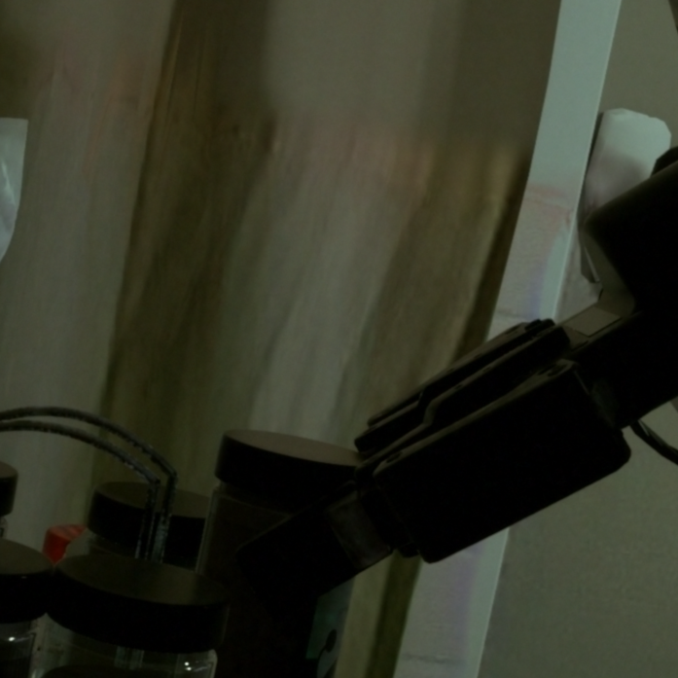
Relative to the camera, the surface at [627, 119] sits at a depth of 1.83 m.
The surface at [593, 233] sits 0.52 m from the camera.
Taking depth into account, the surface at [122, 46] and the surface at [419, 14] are 0.25 m apart.
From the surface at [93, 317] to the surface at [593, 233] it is 1.07 m.
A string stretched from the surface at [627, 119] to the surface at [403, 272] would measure 0.33 m.
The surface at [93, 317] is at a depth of 1.56 m.
